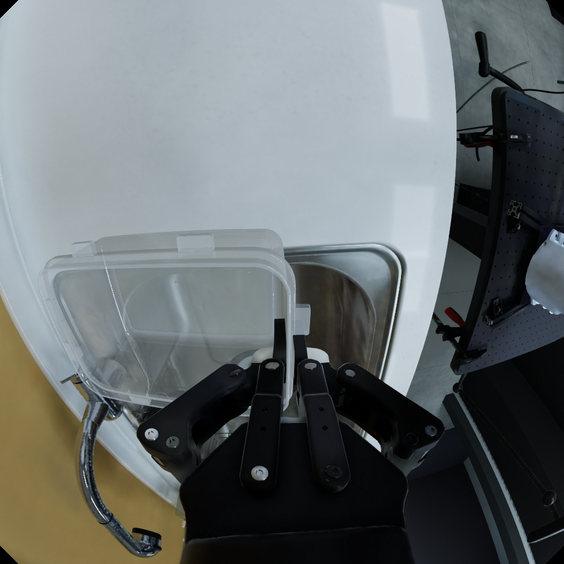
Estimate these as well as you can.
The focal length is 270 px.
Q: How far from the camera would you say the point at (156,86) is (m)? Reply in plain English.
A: The z-distance from the camera to the point at (156,86) is 0.195 metres.
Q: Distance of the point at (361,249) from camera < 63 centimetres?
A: yep
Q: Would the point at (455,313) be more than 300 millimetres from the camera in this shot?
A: yep
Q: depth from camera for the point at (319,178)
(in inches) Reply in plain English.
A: The distance between the lens and the point at (319,178) is 9.7 inches.
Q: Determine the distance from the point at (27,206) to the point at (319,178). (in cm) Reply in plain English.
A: The real-world distance between the point at (27,206) and the point at (319,178) is approximately 39.0 centimetres.
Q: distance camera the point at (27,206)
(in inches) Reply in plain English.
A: From the viewpoint of this photo, the point at (27,206) is 9.4 inches away.
